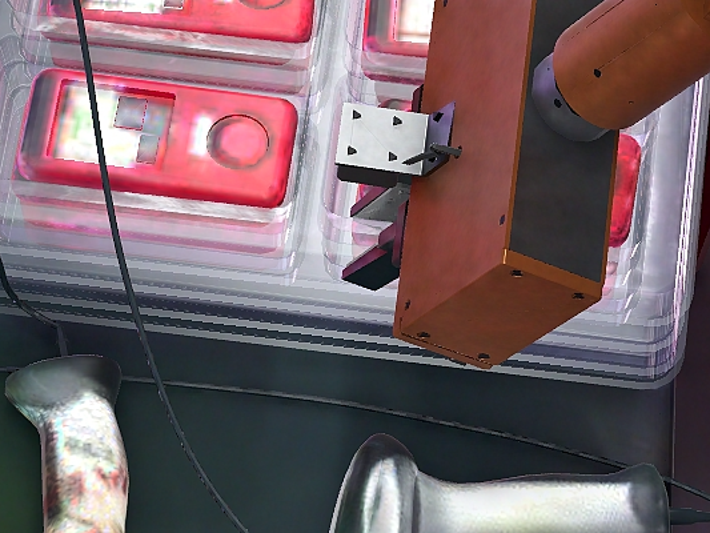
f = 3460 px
Input: Using depth, how far is the black cable @ [203, 477] from the handheld scanner @ [75, 444]? Give it in feet.
Output: approximately 0.3 feet
Input: How far is the black cable @ [203, 477] from where the picture was taken? Give it in feet.
Output: approximately 4.5 feet
Input: Could you estimate how far the handheld scanner @ [75, 444] is from the camera? Give it in feet.
Output: approximately 4.7 feet
Input: How far do you reckon the spot at [517, 175] is from the spot at [582, 123]? Give it in feet.
Output: approximately 0.1 feet
Input: Give me the depth of the spot at [131, 3]. Give it in feet.
Output: approximately 4.9 feet
Input: the camera and the spot at [517, 175] more than 3 feet apart?
Output: yes
